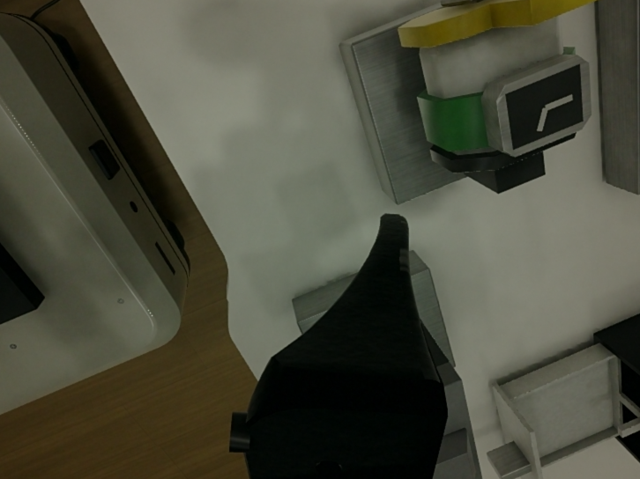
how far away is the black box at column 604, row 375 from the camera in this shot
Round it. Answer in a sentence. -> The camera sees the black box at column 604, row 375 at a depth of 0.34 m.
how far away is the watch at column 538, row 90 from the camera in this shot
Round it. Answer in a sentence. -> The camera sees the watch at column 538, row 90 at a depth of 0.14 m.
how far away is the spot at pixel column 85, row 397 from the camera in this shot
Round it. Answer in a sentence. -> The camera sees the spot at pixel column 85, row 397 at a depth of 1.14 m.
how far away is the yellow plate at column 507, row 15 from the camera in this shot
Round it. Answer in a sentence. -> The camera sees the yellow plate at column 507, row 15 at a depth of 0.13 m.
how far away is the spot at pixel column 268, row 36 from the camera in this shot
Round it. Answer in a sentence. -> The camera sees the spot at pixel column 268, row 36 at a depth of 0.21 m.
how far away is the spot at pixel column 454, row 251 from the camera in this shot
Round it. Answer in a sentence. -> The camera sees the spot at pixel column 454, row 251 at a depth of 0.28 m.
